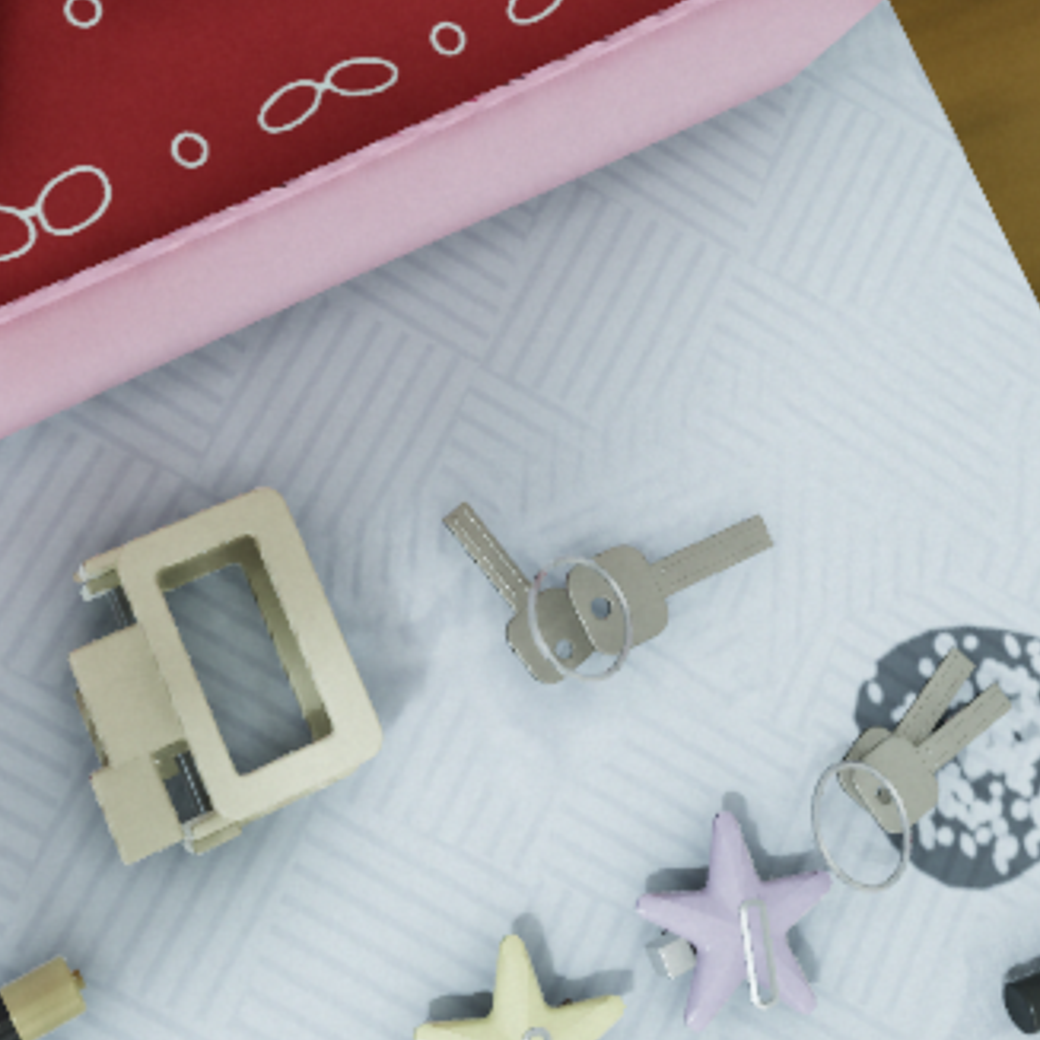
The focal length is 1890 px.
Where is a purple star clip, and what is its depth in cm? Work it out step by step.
Location: (717, 930)
Edge pixels: (722, 811), (747, 985)
Size in the image = sqrt((747 - 722)^2 + (985 - 811)^2) = 176 px
True size: about 3.1 cm
Depth = focal length * true size / size in the image = 1890 * 3.1 / 176 = 33.3 cm
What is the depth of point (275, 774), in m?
0.32
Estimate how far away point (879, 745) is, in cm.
37.1
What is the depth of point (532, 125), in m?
0.31
